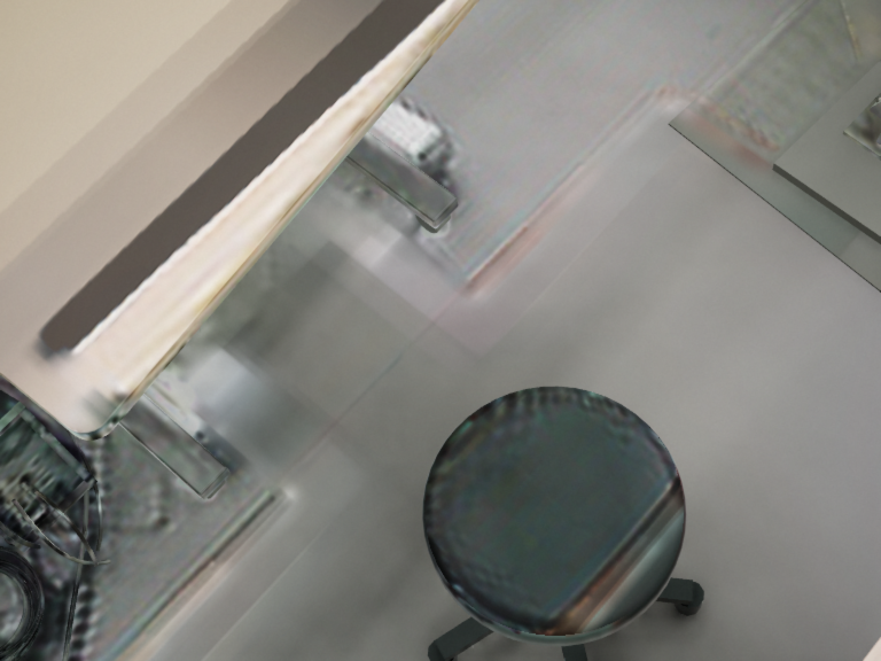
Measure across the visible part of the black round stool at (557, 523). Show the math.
True size ≈ 31.0 cm
Endpoints: (423, 529), (685, 518)
Size in pixels = √((685 − 423)² + (529 − 518)²) = 262 px
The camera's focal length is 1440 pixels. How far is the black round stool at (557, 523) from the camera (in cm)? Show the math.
Depth = focal length × true size ÷ size in pixels = 1440 × 31.0 ÷ 262 = 170.4 cm
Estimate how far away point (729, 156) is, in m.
2.371
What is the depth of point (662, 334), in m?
2.257
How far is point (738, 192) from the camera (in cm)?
234.7
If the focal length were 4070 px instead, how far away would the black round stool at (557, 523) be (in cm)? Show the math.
Depth = focal length × true size ÷ size in pixels = 4070 × 31.0 ÷ 262 = 481.6 cm
